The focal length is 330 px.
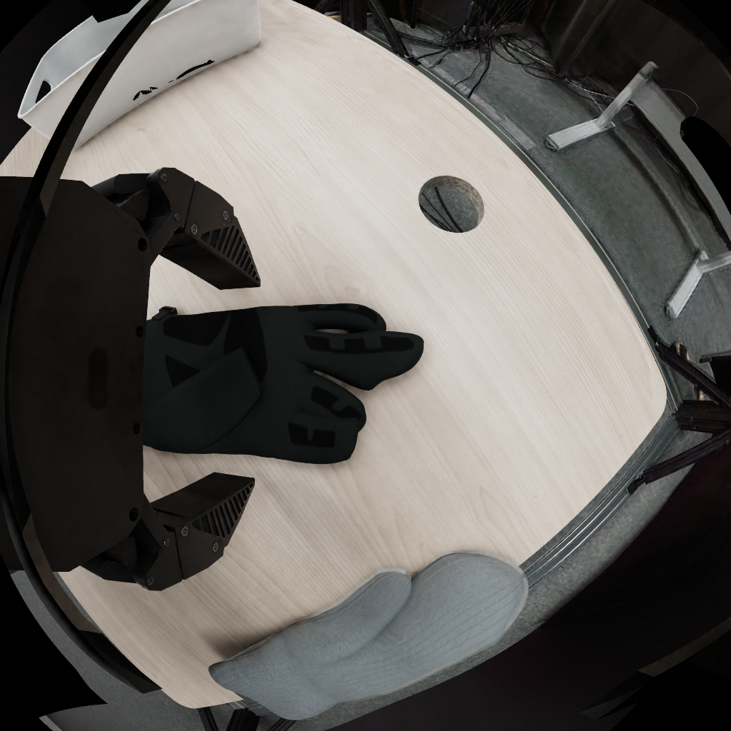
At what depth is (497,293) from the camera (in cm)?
21.0

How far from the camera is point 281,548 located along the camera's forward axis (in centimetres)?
19.9

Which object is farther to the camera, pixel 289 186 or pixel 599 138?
pixel 599 138

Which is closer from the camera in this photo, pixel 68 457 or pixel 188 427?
pixel 68 457

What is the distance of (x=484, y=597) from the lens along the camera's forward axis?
17.0cm

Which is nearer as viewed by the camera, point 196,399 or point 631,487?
point 196,399

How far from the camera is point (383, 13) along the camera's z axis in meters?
0.744

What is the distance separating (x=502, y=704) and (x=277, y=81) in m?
1.474

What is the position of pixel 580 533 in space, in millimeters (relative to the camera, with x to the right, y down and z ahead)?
(675, 527, 794)

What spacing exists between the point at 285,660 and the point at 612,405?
312 mm

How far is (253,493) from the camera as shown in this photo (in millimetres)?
201

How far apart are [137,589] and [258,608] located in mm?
119

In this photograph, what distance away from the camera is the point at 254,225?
211 millimetres

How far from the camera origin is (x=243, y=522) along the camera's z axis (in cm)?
20.0

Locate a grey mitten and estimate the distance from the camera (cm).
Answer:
(291, 669), 16.5 cm

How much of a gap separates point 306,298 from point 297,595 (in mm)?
211

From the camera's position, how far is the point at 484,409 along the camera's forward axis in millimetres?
206

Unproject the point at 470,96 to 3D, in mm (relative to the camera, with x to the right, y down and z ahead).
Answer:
(380, -979, 883)
